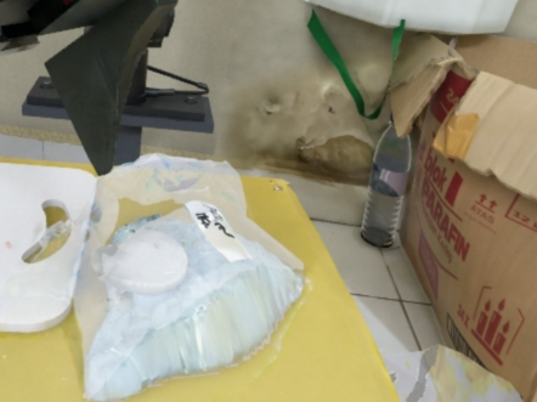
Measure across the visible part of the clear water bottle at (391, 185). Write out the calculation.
Actual size ≈ 5.8 cm
Edge pixels: (369, 181), (405, 188)
Size in the image = √((405 − 369)² + (188 − 181)²) = 37 px
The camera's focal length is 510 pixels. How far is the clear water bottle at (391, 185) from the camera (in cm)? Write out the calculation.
Distance from the camera = focal length × actual size ÷ size in the image = 510 × 5.8 ÷ 37 = 79.9 cm
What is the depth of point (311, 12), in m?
0.76
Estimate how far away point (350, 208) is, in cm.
92.6
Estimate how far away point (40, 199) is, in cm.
43.6
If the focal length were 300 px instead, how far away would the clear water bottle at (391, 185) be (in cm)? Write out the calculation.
Distance from the camera = focal length × actual size ÷ size in the image = 300 × 5.8 ÷ 37 = 47.0 cm
